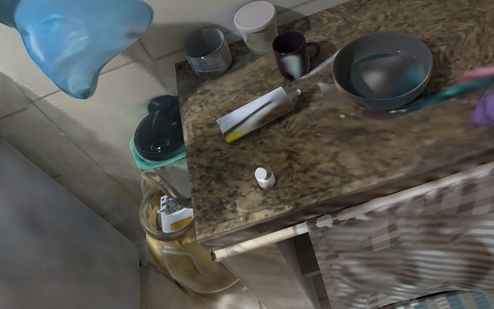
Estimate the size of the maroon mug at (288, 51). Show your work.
Actual size ~ 10.7 cm
Opposite edges: (273, 40), (309, 66)
Apparent size = sqrt((309 - 273)**2 + (66 - 40)**2) = 44 px
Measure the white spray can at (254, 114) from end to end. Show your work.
Actual size ~ 20.1 cm
Opposite edges: (221, 132), (300, 91)
Apparent size = sqrt((300 - 221)**2 + (132 - 91)**2) = 89 px
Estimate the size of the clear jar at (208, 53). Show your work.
Actual size ~ 13.4 cm
Opposite edges: (197, 31), (219, 75)
Apparent size = sqrt((219 - 197)**2 + (75 - 31)**2) = 49 px
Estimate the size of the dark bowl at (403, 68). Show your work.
Actual size ~ 20.9 cm
Opposite edges: (331, 70), (431, 70)
Apparent size = 431 - 331 = 100 px
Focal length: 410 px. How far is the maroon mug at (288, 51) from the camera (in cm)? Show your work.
Distance = focal length * actual size / apparent size = 410 * 10.7 / 44 = 99.7 cm
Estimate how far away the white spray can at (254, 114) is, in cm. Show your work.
Distance = focal length * actual size / apparent size = 410 * 20.1 / 89 = 92.6 cm
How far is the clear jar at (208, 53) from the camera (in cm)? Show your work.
Distance = focal length * actual size / apparent size = 410 * 13.4 / 49 = 112.1 cm
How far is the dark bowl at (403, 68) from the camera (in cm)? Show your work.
Distance = focal length * actual size / apparent size = 410 * 20.9 / 100 = 85.7 cm
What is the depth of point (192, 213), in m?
1.394
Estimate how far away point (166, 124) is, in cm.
119.0
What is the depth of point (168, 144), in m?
1.146
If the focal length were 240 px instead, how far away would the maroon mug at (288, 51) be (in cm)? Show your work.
Distance = focal length * actual size / apparent size = 240 * 10.7 / 44 = 58.4 cm
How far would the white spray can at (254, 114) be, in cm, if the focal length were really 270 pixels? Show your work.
Distance = focal length * actual size / apparent size = 270 * 20.1 / 89 = 61.0 cm
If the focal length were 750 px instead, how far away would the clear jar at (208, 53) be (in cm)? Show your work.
Distance = focal length * actual size / apparent size = 750 * 13.4 / 49 = 205.1 cm
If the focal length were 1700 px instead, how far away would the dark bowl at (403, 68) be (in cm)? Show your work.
Distance = focal length * actual size / apparent size = 1700 * 20.9 / 100 = 355.3 cm
